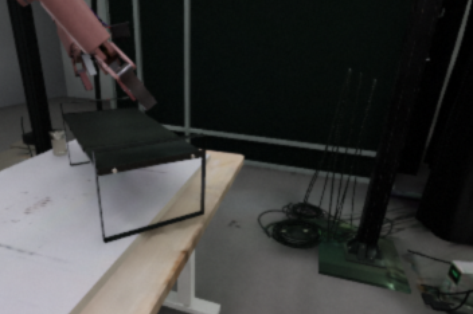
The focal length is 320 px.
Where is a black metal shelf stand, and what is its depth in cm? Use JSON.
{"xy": [129, 138], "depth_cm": 69.1}
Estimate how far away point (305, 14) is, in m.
2.125
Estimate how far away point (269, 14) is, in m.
2.192
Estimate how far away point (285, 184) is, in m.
2.330
